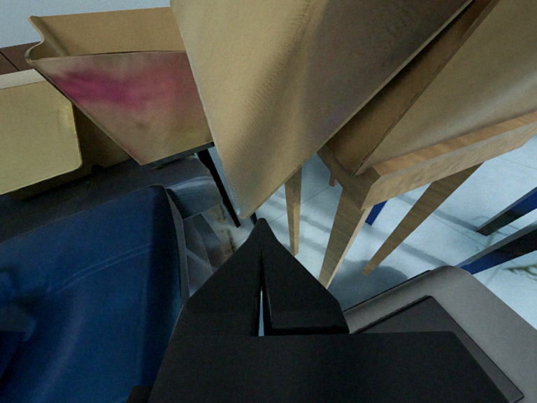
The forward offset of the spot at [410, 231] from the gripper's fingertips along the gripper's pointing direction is 15.0 cm.
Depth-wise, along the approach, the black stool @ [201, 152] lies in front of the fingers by 38.2 cm.
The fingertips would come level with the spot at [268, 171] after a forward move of 1.0 cm.
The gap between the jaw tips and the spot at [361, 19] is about 11.2 cm.
